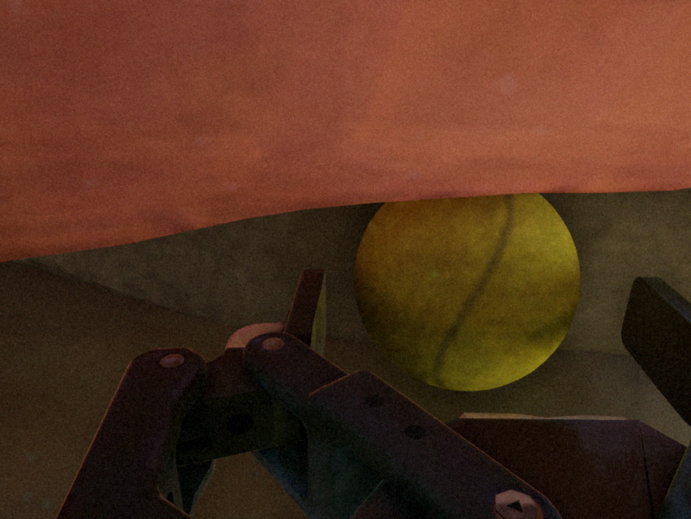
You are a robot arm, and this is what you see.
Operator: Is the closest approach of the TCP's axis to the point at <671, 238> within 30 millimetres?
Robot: no
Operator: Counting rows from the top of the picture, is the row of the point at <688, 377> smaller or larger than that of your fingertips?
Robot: larger
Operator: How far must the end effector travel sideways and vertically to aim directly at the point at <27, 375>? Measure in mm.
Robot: 151 millimetres to the left / 41 millimetres down
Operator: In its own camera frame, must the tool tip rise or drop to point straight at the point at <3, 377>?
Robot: down
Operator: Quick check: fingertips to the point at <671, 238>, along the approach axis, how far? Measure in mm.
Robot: about 7 millimetres
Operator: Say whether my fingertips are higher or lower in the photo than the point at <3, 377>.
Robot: higher
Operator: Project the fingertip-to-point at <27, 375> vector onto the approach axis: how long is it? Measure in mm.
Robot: about 10 millimetres
